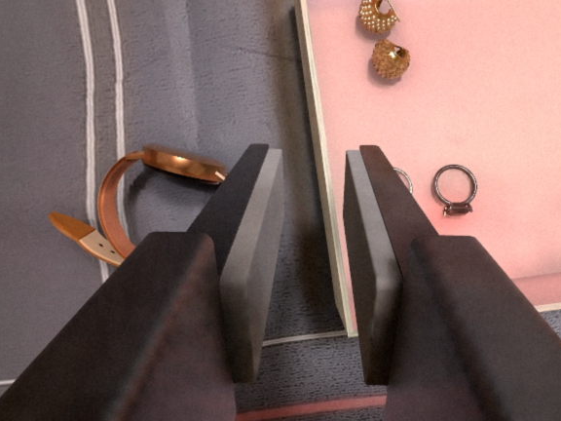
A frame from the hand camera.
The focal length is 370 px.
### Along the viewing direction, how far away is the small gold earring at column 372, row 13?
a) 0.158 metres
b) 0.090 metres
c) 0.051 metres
a

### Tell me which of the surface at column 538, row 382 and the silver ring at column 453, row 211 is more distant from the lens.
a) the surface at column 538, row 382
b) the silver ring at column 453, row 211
b

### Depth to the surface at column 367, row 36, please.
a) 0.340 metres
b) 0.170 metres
b

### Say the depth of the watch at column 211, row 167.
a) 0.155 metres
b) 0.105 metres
a

